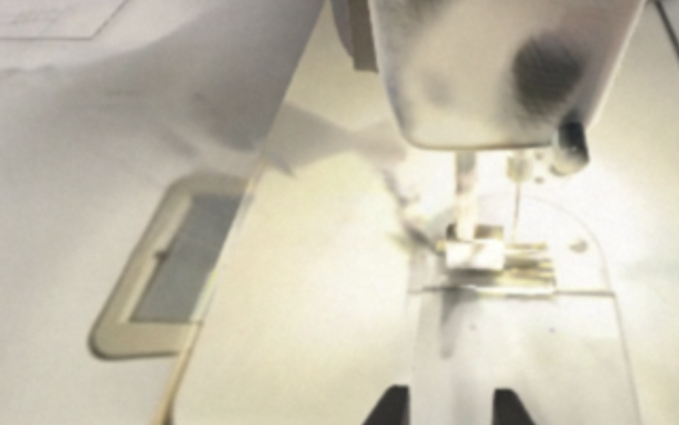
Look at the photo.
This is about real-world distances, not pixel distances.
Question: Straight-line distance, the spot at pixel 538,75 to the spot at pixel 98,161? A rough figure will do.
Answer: 19 centimetres

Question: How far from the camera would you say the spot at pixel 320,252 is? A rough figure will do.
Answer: 22 centimetres

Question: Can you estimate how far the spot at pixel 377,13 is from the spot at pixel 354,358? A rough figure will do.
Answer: 10 centimetres

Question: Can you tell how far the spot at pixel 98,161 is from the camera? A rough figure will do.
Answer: 27 centimetres

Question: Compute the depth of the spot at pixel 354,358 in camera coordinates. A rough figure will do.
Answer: 19 centimetres

